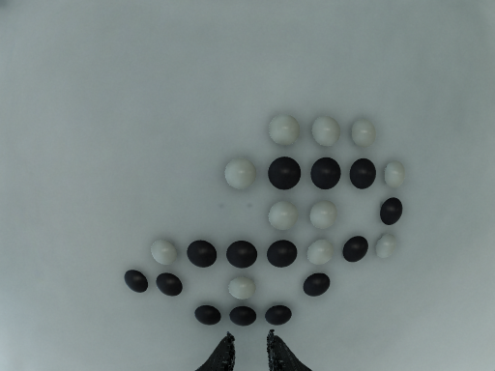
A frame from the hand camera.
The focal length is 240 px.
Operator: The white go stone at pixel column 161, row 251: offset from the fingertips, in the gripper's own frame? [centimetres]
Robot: left by 5.3, up by 3.9, forward by 3.1
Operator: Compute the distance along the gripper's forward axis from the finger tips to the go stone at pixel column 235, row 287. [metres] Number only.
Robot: 0.032
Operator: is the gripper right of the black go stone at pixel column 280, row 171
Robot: no
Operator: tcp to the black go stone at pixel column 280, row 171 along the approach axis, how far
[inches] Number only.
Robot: 1.2
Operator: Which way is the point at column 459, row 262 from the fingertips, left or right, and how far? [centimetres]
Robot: right by 18.5
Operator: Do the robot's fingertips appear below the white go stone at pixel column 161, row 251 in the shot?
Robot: yes
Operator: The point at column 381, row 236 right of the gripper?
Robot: yes
